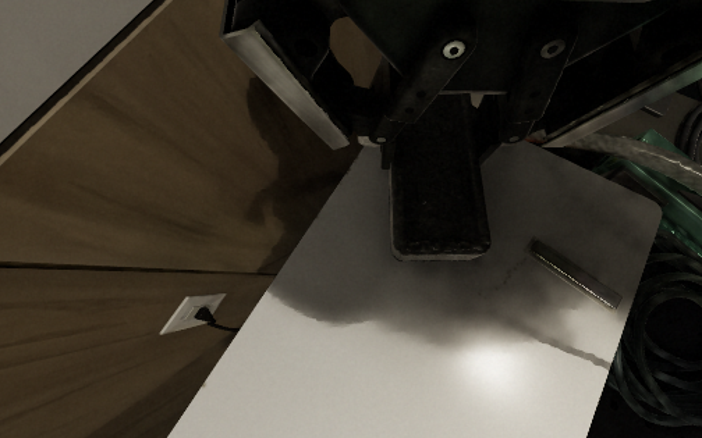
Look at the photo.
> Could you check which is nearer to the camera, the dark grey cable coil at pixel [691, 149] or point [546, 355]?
point [546, 355]
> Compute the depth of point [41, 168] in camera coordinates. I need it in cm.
30.4 centimeters
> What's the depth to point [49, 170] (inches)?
12.2 inches
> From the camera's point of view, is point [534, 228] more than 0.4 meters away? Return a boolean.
false
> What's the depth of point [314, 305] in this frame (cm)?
17.7 centimeters
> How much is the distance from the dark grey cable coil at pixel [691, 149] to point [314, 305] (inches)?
13.9 inches
